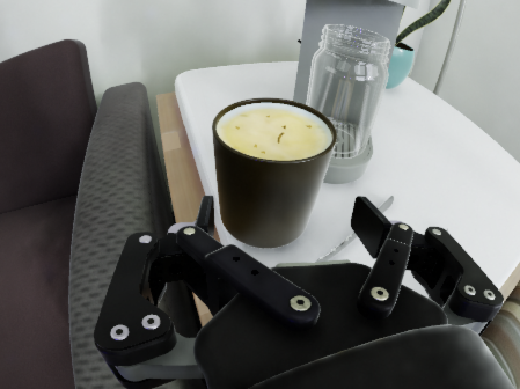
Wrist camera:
<question>In the approach direction, what's the distance between the fingertips and the coffee maker drip tray at (357, 171) (millimeters)?</question>
<answer>103 millimetres</answer>
<question>what depth is the clear glass jar at (344, 102) at
I need it in millimeters.</question>
<answer>225 millimetres</answer>
<question>Can you tell me the distance from the gripper's fingers to the surface at (83, 202) (millimeters)?</question>
<answer>308 millimetres</answer>
<question>Find the gripper displacement, left-right and up-down in the camera view, that aligns it with the clear glass jar at (344, 102). I need it in millimeters.</question>
<answer>69 millimetres to the right, 58 millimetres up</answer>
